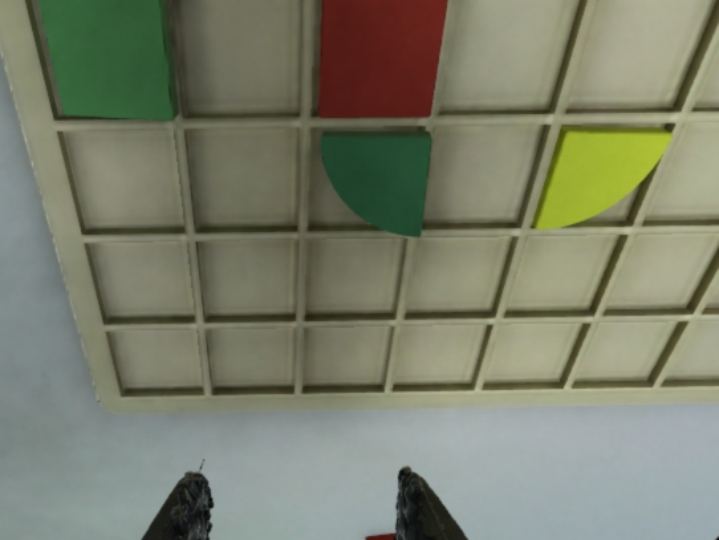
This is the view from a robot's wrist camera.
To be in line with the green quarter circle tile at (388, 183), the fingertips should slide 0.022m right.
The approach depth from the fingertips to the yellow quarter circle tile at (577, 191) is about 0.061m.
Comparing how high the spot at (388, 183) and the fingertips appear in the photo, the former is higher.
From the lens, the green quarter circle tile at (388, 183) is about 0.136m away.
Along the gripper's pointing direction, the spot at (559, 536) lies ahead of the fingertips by 0.066m.
